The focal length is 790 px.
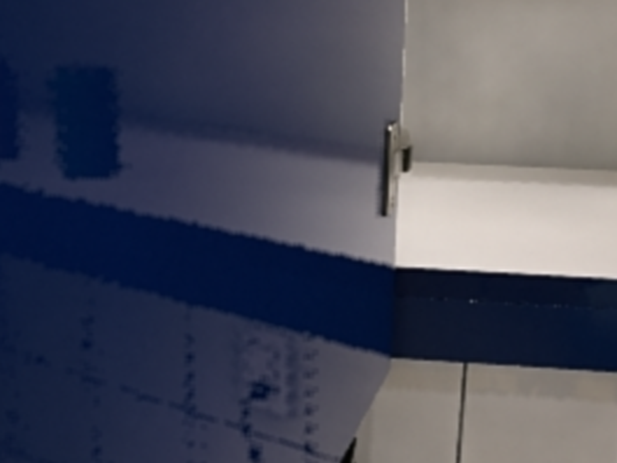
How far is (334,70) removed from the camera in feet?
1.23

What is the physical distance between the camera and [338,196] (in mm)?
406

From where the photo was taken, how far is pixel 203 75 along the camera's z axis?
0.832 feet

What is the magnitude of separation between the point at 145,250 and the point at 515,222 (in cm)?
48.1

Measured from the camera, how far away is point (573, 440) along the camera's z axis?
0.96 m

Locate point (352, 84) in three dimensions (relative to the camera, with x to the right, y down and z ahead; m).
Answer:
(0.023, -0.075, 0.406)

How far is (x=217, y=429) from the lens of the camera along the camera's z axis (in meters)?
0.30

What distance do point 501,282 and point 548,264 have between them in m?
0.04

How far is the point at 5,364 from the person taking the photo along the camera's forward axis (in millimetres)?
182

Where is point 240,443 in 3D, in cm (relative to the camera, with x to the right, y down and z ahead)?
(-2.6, 8.4, 31.9)

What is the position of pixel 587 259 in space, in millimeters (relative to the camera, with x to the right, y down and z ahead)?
(207, 21, 574)

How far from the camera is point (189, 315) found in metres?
0.26

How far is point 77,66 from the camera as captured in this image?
0.634ft

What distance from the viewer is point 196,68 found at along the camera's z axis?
249 mm
